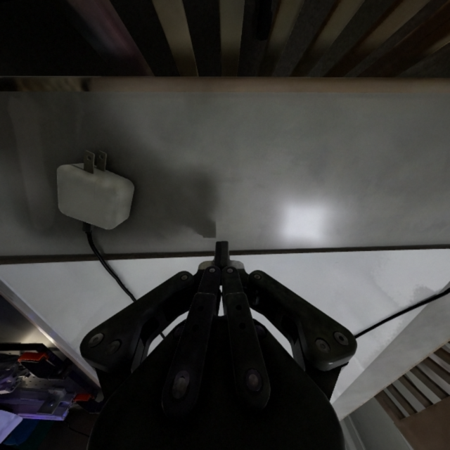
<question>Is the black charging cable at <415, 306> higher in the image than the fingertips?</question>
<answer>No</answer>
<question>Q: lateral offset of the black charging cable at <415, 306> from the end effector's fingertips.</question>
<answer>Right 28.7 centimetres</answer>
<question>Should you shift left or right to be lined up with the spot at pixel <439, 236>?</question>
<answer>Right</answer>
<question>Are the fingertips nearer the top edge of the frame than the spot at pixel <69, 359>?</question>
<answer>Yes</answer>
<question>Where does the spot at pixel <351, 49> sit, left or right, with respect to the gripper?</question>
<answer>Right</answer>
